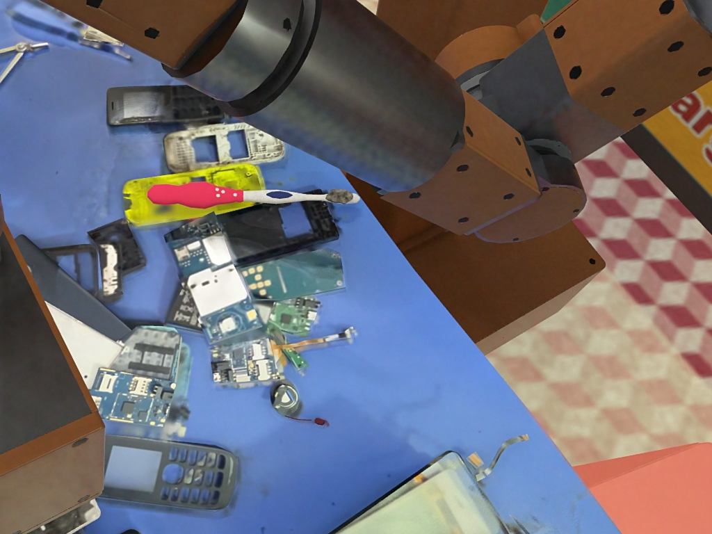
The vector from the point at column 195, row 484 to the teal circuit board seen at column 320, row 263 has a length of 0.198 m.
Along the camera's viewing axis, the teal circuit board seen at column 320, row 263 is 0.547 m out.
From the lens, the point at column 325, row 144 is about 0.235 m away.
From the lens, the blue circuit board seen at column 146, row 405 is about 0.461 m away.
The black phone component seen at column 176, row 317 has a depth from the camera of 0.510 m.
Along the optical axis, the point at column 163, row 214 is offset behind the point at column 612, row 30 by 0.243 m.
